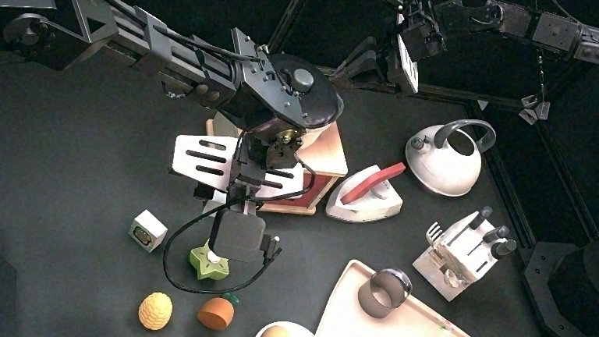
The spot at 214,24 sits 103.1 cm from the camera.
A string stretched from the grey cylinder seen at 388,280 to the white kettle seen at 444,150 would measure 25.6 cm.
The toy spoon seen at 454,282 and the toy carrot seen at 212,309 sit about 34.7 cm from each other.
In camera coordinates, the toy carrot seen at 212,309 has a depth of 78.3 cm.
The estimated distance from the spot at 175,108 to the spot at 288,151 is 37.6 cm.
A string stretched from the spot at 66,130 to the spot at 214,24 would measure 28.2 cm.
